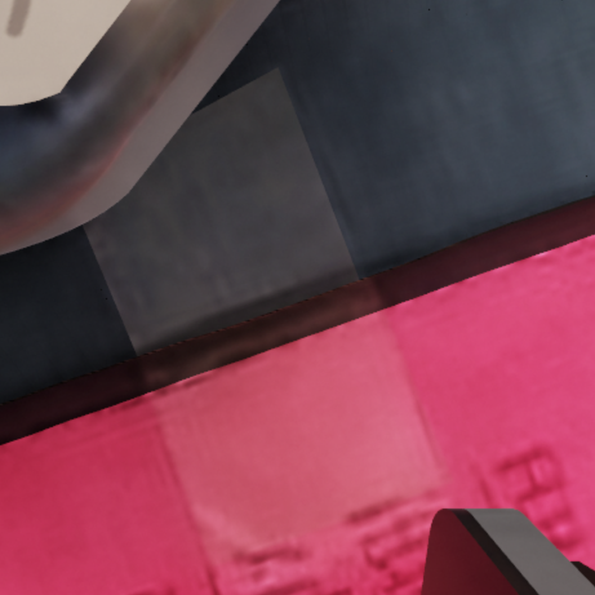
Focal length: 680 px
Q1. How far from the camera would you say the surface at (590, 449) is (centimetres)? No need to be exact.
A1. 16 cm

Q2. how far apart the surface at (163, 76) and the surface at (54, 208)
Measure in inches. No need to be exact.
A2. 1 in

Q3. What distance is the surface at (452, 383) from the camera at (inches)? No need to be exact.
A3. 6 in

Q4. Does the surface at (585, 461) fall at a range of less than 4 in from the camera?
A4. no

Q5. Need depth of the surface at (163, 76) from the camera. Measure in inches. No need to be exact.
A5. 4 in

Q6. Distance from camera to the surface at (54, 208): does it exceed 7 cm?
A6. yes

